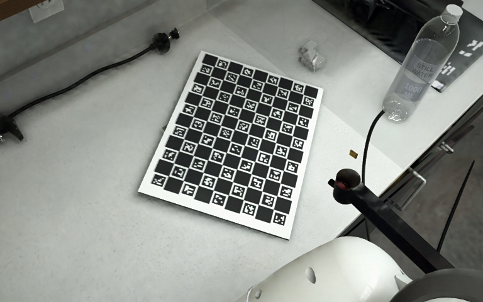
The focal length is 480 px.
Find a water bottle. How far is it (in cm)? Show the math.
Position in the image: (413, 70)
Edges: (405, 58), (436, 77)
Apparent span = √((436 - 405)² + (77 - 58)²) = 36 px
True span ≈ 7.1 cm
Depth = focal length × true span / apparent span = 480 × 7.1 / 36 = 94.7 cm
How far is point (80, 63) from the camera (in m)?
1.023
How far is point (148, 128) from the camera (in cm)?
100.0
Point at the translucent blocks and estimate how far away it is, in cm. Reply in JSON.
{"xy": [309, 47], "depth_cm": 114.7}
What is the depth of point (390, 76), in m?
1.149
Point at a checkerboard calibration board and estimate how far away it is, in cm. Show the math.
Position in the image: (241, 178)
Edges: (169, 121), (306, 164)
Apparent span = √((306 - 169)² + (164 - 121)²) = 144 px
True span ≈ 29.2 cm
Depth = focal length × true span / apparent span = 480 × 29.2 / 144 = 97.3 cm
